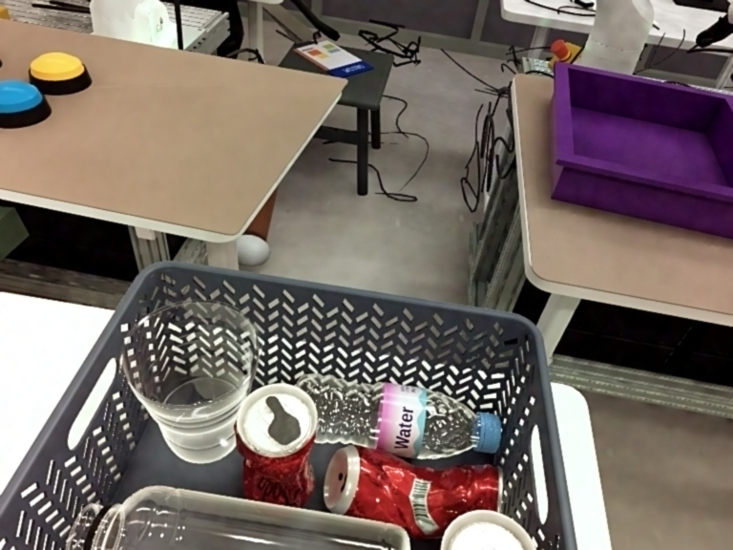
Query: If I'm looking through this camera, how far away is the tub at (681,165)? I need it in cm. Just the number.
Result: 86.2
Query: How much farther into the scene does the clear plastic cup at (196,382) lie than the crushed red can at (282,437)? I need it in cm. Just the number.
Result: 10.1
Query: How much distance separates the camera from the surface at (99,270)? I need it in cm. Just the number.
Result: 154.1
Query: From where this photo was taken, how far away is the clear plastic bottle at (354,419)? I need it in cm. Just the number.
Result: 42.0
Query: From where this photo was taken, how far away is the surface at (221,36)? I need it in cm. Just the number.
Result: 153.6
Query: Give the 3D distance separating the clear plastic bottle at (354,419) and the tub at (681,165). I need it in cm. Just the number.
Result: 72.6
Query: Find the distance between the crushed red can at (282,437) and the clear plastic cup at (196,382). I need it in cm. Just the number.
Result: 13.4
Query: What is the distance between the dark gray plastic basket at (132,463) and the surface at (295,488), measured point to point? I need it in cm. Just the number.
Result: 13.9
